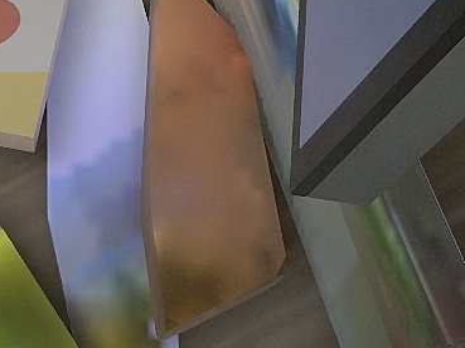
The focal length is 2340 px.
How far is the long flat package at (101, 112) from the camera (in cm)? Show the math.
Real size ≈ 3.5 cm
Edges: (46, 118), (144, 109)
Size in the image = √((144 - 46)² + (118 - 109)²) = 98 px
Distance = focal length × real size / size in the image = 2340 × 3.5 / 98 = 83.6 cm
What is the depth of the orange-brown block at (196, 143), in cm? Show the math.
Real size ≈ 4.2 cm
Edges: (142, 151), (262, 134)
Size in the image = √((262 - 142)² + (151 - 134)²) = 121 px
Distance = focal length × real size / size in the image = 2340 × 4.2 / 121 = 81.2 cm
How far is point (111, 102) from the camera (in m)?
0.823
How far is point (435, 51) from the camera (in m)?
0.564
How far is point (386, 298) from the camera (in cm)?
72.1
